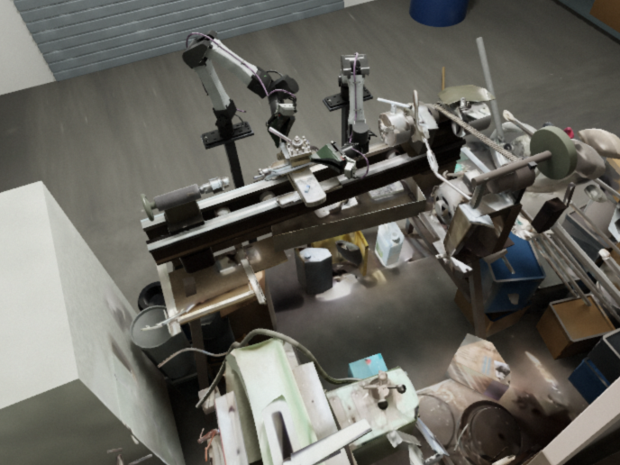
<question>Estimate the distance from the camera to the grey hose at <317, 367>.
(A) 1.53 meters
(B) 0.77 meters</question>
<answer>A</answer>
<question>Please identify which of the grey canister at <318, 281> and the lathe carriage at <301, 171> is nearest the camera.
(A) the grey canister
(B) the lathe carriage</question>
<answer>B</answer>
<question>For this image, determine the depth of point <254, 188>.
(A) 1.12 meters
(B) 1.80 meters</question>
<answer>B</answer>
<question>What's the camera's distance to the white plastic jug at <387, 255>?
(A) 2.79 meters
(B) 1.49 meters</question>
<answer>A</answer>
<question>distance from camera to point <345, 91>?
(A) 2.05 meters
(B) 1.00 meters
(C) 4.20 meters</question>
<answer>A</answer>
